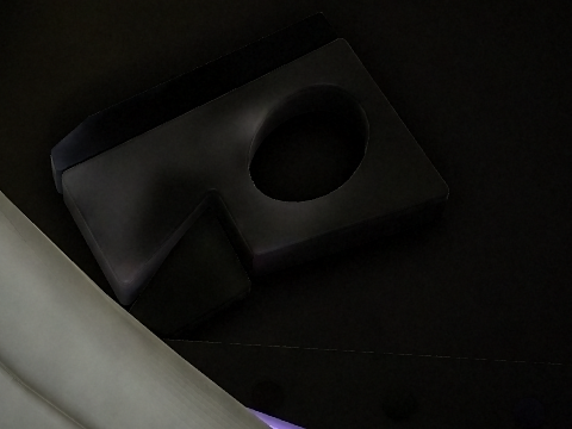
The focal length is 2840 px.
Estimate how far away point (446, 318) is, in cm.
56.2
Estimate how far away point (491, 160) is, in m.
0.575
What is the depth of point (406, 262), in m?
0.566
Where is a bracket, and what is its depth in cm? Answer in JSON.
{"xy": [138, 190], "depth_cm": 55.6}
